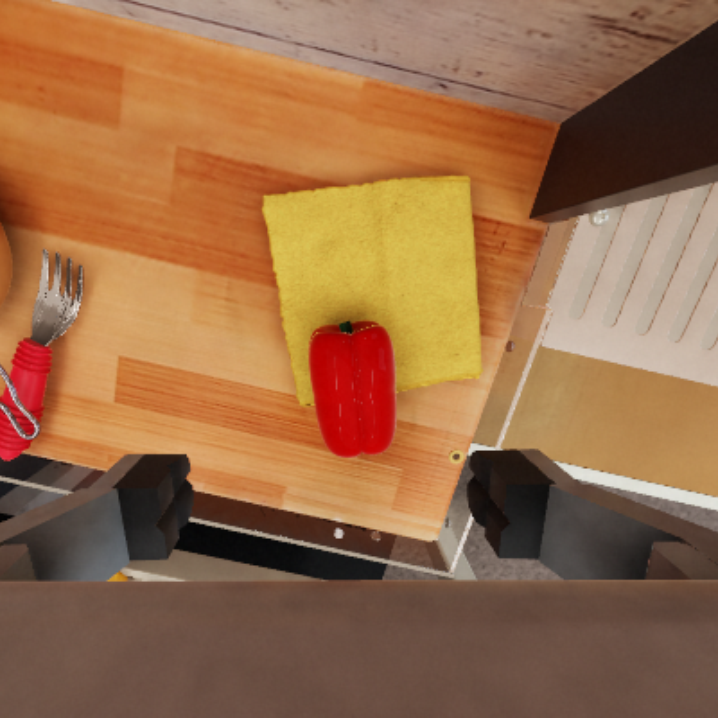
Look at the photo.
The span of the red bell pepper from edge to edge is 4 centimetres.
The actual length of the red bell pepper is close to 7 centimetres.
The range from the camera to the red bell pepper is 17 centimetres.
